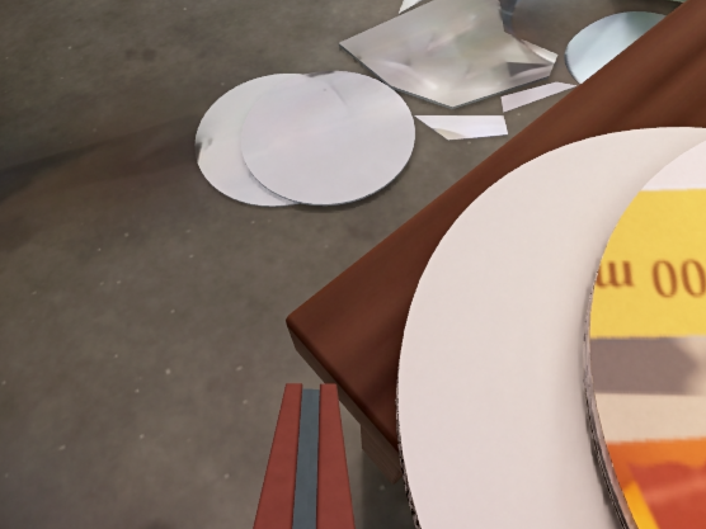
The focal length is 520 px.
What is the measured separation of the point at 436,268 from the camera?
0.170 m

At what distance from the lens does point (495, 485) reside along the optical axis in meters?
0.139

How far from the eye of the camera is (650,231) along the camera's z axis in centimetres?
16.3

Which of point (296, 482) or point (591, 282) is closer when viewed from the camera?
point (296, 482)

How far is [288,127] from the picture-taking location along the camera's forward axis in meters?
0.612

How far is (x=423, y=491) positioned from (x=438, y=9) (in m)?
0.703

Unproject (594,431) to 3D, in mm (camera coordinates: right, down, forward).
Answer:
(63, 44, 140)

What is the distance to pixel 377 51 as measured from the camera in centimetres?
67.1

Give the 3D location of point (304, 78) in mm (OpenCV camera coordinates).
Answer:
(-62, -235, 650)

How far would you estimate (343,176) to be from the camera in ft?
1.889

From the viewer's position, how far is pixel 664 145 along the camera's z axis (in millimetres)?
191

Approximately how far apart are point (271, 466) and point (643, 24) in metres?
0.775

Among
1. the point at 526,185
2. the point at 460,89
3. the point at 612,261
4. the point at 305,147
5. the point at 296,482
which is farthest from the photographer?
the point at 460,89

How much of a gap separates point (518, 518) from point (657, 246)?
0.292 ft

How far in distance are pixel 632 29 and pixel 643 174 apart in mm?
615

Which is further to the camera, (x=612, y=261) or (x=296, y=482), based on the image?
(x=612, y=261)

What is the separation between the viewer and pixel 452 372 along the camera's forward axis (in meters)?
0.154
